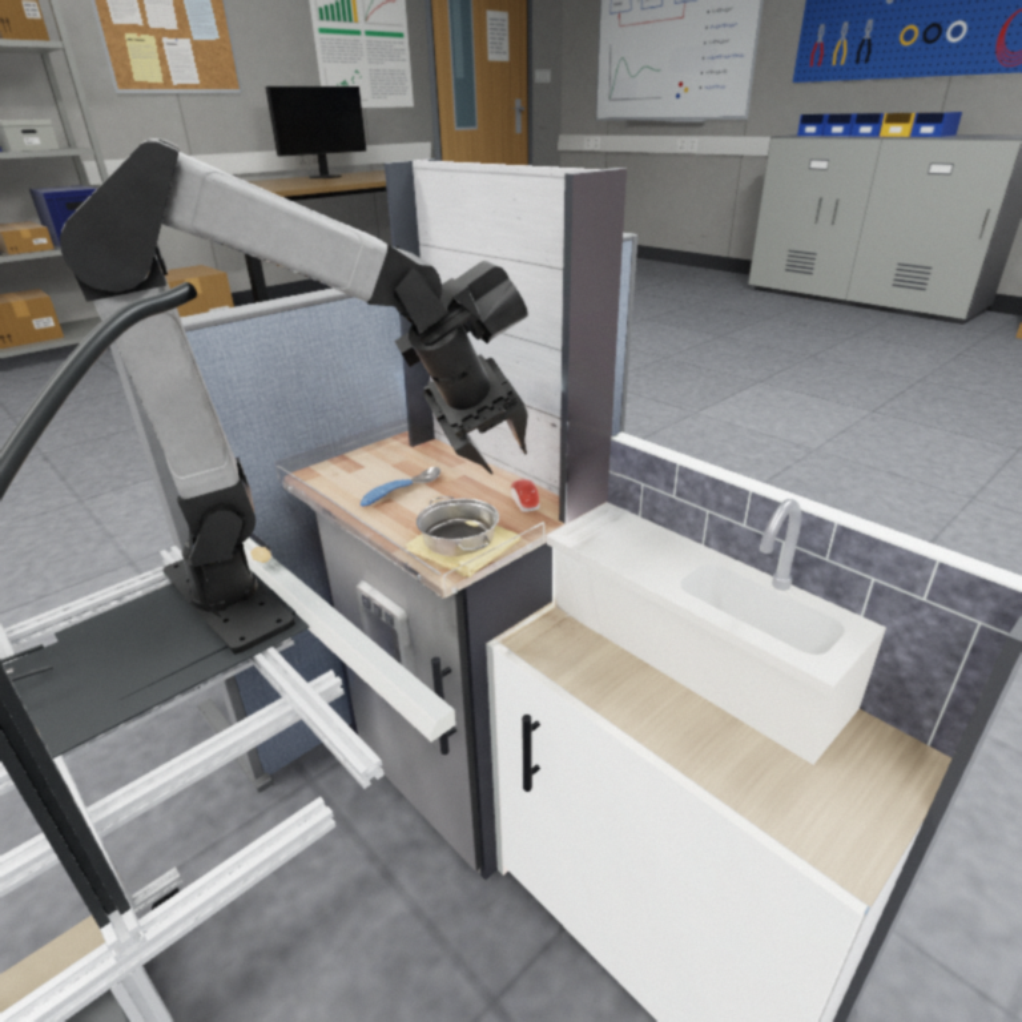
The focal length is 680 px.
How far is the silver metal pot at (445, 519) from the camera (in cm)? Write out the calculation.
True size ≈ 9.6 cm
Opposite edges: (417, 526), (494, 526)
Size in pixels = 494 - 417 = 77 px
Depth = focal length * true size / size in pixels = 680 * 9.6 / 77 = 84.8 cm
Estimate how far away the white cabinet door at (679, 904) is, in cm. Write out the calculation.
True size ≈ 45.4 cm
Opposite edges: (499, 776), (823, 1007)
Size in pixels = sqrt((823 - 499)^2 + (1007 - 776)^2) = 398 px
Depth = focal length * true size / size in pixels = 680 * 45.4 / 398 = 77.6 cm
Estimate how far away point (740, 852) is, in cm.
65.0
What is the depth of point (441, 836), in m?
1.164
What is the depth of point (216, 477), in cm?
66.3
